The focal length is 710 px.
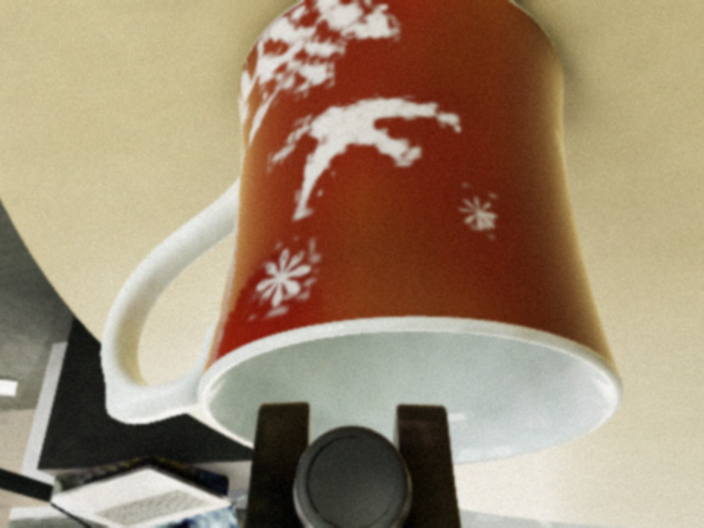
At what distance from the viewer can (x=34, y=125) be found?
21.4 cm

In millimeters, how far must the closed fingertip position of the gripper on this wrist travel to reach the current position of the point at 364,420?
93

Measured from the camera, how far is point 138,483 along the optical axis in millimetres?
1384

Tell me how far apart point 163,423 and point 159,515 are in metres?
0.217

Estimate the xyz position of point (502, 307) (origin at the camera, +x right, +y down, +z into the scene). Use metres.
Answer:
(0.026, 0.008, 0.123)

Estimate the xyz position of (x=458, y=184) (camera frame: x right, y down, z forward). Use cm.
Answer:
(2.1, -1.6, 13.8)

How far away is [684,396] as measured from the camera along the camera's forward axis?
407 millimetres

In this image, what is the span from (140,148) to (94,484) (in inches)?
53.01

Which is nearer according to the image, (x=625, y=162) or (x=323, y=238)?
(x=323, y=238)

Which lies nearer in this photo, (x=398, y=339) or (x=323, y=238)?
(x=323, y=238)

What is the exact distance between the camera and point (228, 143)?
22.0 cm

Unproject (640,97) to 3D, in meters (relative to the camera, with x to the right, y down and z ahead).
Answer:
(0.082, -0.047, 0.201)

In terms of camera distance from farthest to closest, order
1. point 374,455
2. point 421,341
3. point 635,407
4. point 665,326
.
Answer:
point 635,407 > point 665,326 > point 421,341 > point 374,455

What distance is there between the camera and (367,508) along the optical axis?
0.077m

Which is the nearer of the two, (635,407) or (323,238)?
(323,238)

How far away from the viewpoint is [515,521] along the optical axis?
5.899 ft

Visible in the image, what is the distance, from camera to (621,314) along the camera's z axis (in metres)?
0.318

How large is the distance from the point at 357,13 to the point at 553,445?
11.5cm

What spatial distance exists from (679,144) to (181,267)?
156mm

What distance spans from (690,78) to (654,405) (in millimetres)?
278

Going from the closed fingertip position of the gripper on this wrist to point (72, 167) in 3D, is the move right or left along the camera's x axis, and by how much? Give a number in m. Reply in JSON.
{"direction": "left", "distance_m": 0.092}

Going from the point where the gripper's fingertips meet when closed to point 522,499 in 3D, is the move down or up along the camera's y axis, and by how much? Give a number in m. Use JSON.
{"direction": "down", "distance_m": 0.187}

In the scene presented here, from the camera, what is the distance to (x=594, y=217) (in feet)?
0.828

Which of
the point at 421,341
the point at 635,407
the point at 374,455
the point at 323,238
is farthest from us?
the point at 635,407

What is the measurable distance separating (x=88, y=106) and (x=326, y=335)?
0.126 metres

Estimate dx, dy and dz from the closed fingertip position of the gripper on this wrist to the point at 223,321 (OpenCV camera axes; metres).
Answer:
(-0.026, -0.015, 0.039)

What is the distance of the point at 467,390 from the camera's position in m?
0.196
